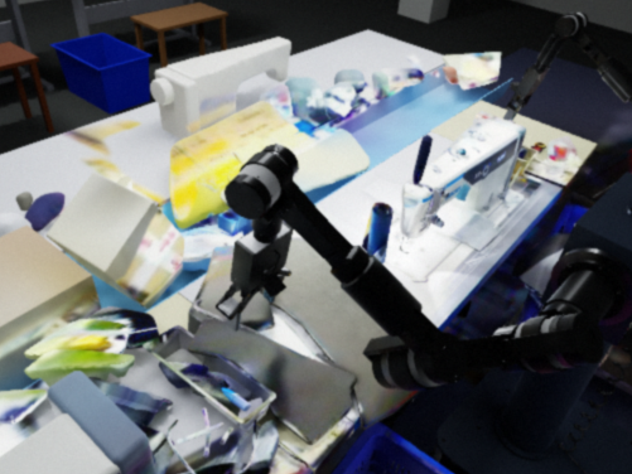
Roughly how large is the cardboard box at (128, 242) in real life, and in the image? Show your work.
Actual span: about 29.9 cm
Edge pixels: (72, 199), (176, 278)
Span in pixels = sqrt((176 - 72)^2 + (278 - 199)^2) = 131 px
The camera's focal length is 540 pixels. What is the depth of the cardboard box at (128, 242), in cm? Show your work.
Depth = focal length * actual span / span in pixels = 540 * 29.9 / 131 = 123.3 cm
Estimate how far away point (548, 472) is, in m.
1.550
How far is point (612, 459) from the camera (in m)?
1.601
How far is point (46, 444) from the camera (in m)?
0.753
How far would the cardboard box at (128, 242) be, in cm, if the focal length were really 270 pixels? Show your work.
Depth = focal length * actual span / span in pixels = 270 * 29.9 / 131 = 61.6 cm
